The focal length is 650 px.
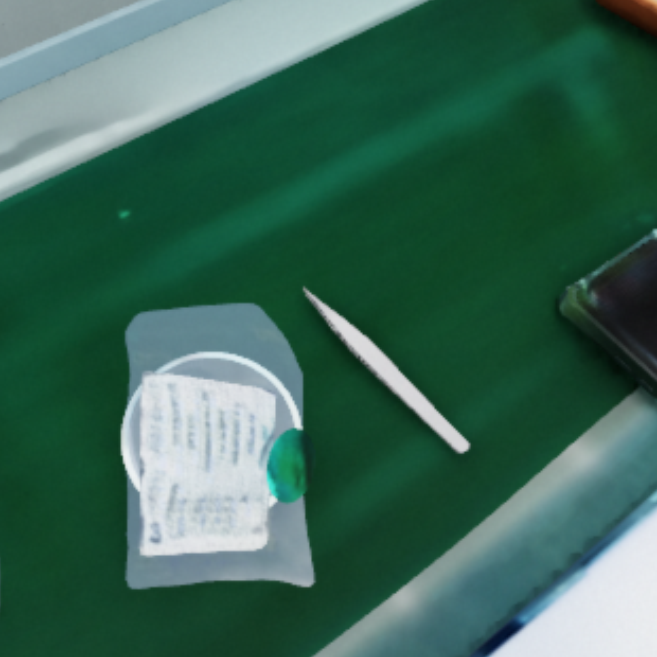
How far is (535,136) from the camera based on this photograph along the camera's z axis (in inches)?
17.19

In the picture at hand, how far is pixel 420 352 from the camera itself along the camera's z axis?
0.35m

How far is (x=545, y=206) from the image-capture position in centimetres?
41.0

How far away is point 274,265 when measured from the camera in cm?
36.2

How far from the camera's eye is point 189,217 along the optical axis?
1.211 feet

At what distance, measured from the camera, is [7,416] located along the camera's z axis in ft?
0.97

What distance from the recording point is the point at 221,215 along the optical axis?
0.37 meters

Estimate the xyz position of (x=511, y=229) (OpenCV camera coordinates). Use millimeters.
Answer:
(95, -58, 398)

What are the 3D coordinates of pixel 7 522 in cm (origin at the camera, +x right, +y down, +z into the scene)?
(-14.8, 8.7, 27.5)

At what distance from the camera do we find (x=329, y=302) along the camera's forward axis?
0.36m
